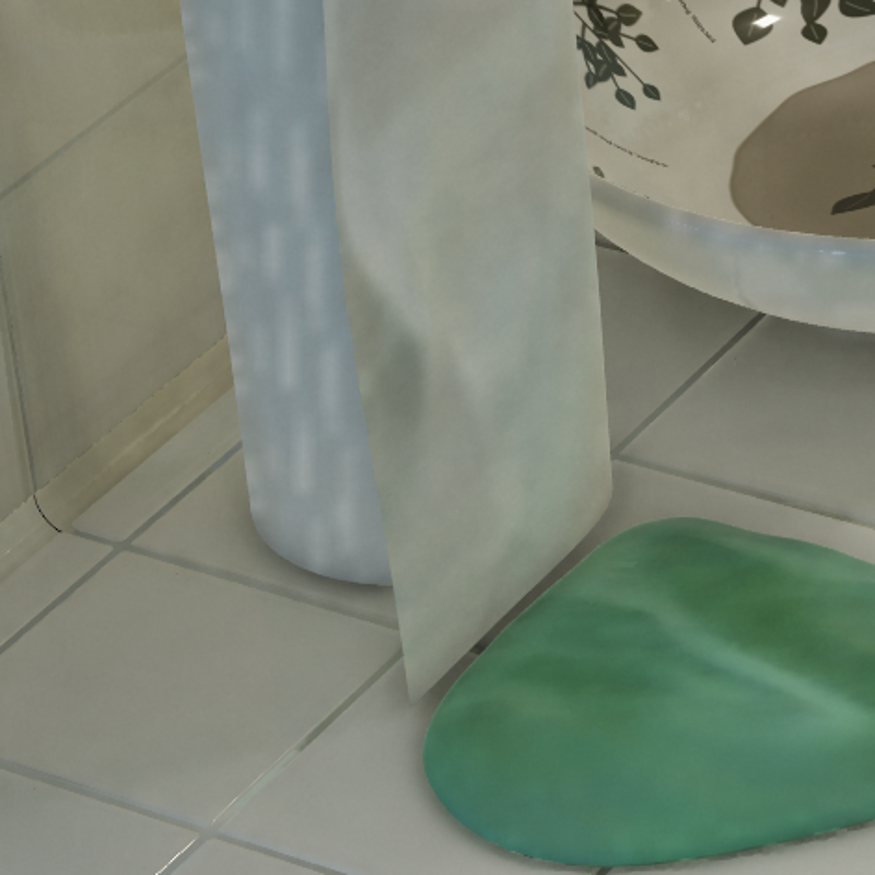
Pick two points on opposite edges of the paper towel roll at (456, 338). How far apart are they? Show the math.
Physical size ≈ 11.2 cm
Edges: (231, 360), (600, 325)
Size in the image = √((600 − 231)² + (360 − 325)²) = 371 px
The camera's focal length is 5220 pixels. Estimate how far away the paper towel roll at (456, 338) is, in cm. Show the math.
Distance = focal length × physical size ÷ size in the image = 5220 × 11.2 ÷ 371 = 157.6 cm
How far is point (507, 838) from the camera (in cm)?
147.8
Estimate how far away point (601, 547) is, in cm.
158.9
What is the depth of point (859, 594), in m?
1.549
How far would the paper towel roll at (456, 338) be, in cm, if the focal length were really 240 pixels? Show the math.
Distance = focal length × physical size ÷ size in the image = 240 × 11.2 ÷ 371 = 7.2 cm
